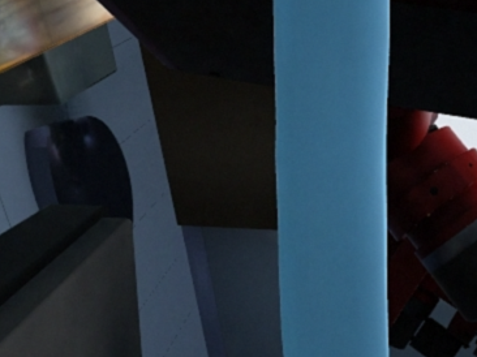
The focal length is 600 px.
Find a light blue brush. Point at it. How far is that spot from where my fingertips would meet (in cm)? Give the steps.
Where the fingertips would meet: pixel (327, 332), depth ≈ 6.9 cm
Light blue brush: pixel (351, 327), depth ≈ 8.2 cm
Forward = object depth − fingertip depth = 8.2 − 6.9 = 1.3 cm
Right of the fingertips ≈ 0.4 cm
Down from the fingertips ≈ 0.2 cm
Straight-line distance = √(forward² + right² + down²) = √(1.3² + 0.4² + 0.2²) = 1.4 cm
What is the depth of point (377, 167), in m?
0.073
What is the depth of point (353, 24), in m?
0.066
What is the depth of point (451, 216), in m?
0.298
